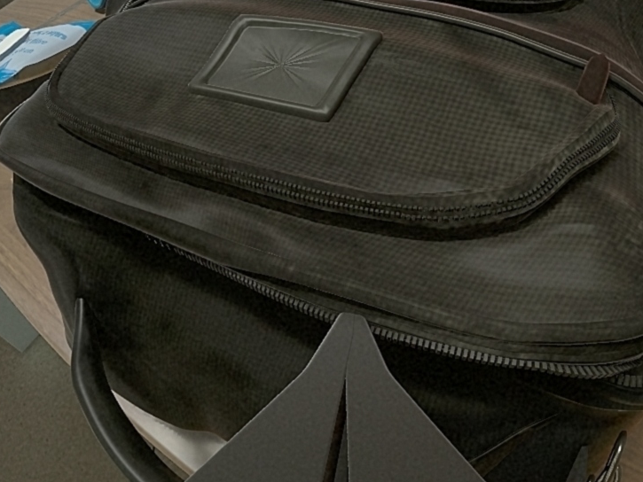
Q: Measure the spot at <376, 210> to the spot at <554, 473>, straight line. I need it in mm.
A: 96 millimeters.
Q: How far back from the lens is the spot at <554, 473>? I need it in mm.
A: 118 millimeters.
Q: How far into the scene is the spot at <474, 256>, counting from the camera? I need it in mm.
A: 104 millimeters.
Q: What's the camera's distance to the spot at <585, 371>? I need it in mm.
A: 86 millimeters.
Q: How far into the scene is the spot at <376, 210>, counting from the camera? I need it in mm.
A: 110 millimeters.
Q: The spot at <14, 396> vs the spot at <50, 51>: is the first one farther from the camera?
A: Yes.
Q: What's the distance to the spot at <196, 379> from the camera position? I need it in mm.
A: 163 millimeters.
